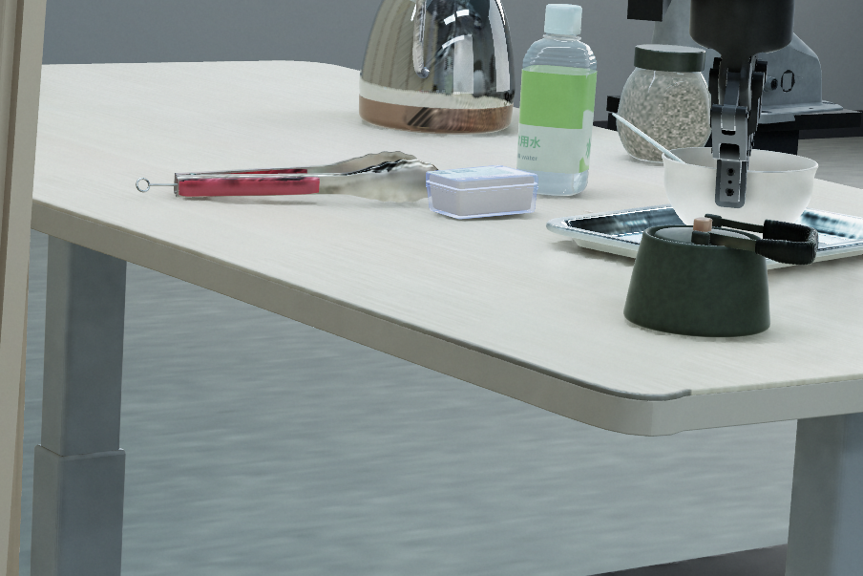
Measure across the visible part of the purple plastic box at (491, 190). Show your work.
Physical size ≈ 8.9 cm
Endpoints: (427, 196), (538, 186)
Apparent size = √((538 - 427)² + (196 - 186)²) = 111 px
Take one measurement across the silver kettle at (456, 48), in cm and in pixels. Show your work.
Physical size ≈ 14.2 cm
Endpoints: (367, 37), (513, 55)
Apparent size = √((513 - 367)² + (55 - 37)²) = 147 px
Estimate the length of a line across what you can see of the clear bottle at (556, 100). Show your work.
Physical size ≈ 13.4 cm
Endpoints: (551, 195), (561, 34)
Apparent size = √((561 - 551)² + (195 - 34)²) = 161 px
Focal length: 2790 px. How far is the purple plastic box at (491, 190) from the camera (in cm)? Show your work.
Distance = focal length × physical size / apparent size = 2790 × 8.9 / 111 = 223.7 cm
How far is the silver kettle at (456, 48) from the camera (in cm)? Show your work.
Distance = focal length × physical size / apparent size = 2790 × 14.2 / 147 = 269.5 cm
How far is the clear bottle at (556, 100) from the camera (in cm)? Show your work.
Distance = focal length × physical size / apparent size = 2790 × 13.4 / 161 = 232.2 cm
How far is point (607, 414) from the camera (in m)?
1.630
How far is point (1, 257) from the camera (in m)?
1.116
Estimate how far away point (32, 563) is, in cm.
294.6
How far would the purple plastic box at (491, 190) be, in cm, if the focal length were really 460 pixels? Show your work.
Distance = focal length × physical size / apparent size = 460 × 8.9 / 111 = 36.9 cm
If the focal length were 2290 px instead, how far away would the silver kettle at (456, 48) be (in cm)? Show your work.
Distance = focal length × physical size / apparent size = 2290 × 14.2 / 147 = 221.2 cm
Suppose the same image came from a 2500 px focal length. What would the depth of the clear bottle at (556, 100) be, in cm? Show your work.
Distance = focal length × physical size / apparent size = 2500 × 13.4 / 161 = 208.1 cm
